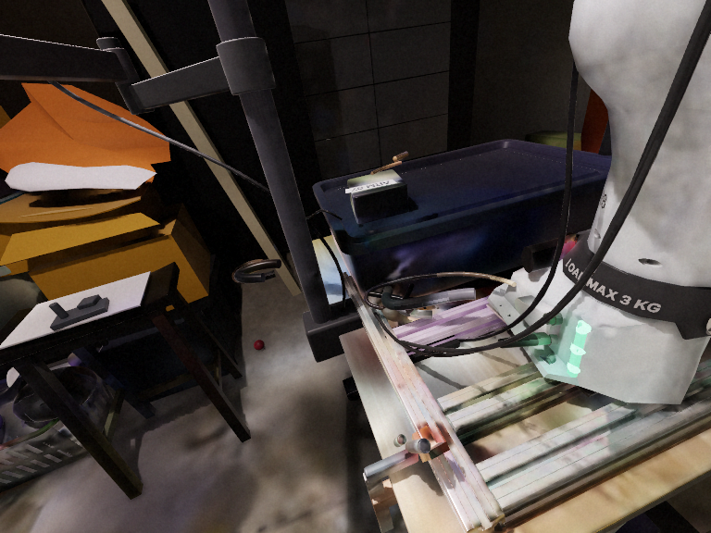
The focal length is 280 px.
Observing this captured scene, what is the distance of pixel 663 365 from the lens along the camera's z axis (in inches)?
10.49

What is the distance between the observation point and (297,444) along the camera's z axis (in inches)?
42.09

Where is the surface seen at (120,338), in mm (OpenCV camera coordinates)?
(-1002, 306, 1200)

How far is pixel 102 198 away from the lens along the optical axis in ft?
3.459

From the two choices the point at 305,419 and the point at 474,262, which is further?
the point at 305,419

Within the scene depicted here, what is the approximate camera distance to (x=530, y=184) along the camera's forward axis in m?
0.542

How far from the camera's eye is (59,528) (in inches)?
37.54

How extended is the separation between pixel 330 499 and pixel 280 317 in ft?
3.210

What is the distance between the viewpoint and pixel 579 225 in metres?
0.555

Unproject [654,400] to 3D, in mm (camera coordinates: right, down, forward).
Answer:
(302, 135, 284)

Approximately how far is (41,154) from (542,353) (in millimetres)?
1596

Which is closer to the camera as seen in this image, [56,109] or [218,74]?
[218,74]

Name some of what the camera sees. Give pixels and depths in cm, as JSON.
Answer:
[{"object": "small black box", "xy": [374, 196], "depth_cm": 48.9}, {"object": "thin curved cord", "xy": [442, 274], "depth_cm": 45.8}, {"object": "dark grey block", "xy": [88, 307], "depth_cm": 76.4}, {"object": "dark wooden stool", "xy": [115, 467], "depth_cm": 93.3}, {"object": "white board", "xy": [36, 319], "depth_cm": 78.4}]

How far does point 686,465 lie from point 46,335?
1.253 meters

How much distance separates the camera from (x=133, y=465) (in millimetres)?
1092

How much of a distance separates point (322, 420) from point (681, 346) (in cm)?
112.1

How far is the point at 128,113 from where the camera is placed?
1141mm

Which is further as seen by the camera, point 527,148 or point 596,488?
point 527,148
